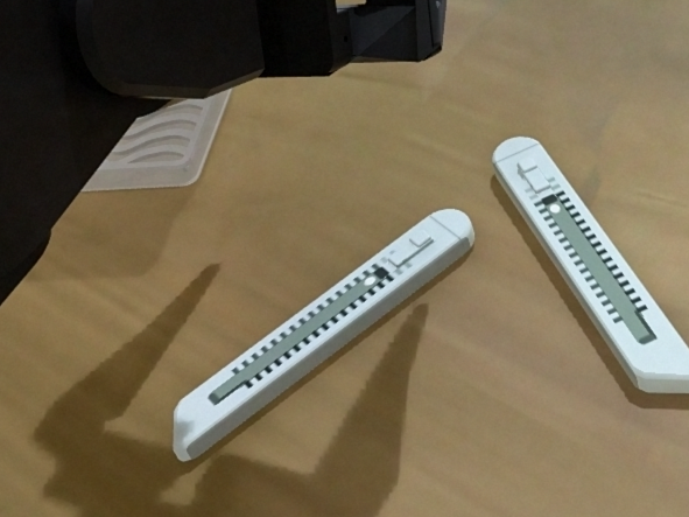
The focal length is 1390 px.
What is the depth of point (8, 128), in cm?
35.6
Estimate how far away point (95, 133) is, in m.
0.384
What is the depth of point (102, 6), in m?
0.371
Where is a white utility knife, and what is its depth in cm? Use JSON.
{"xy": [215, 418], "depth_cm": 54.3}
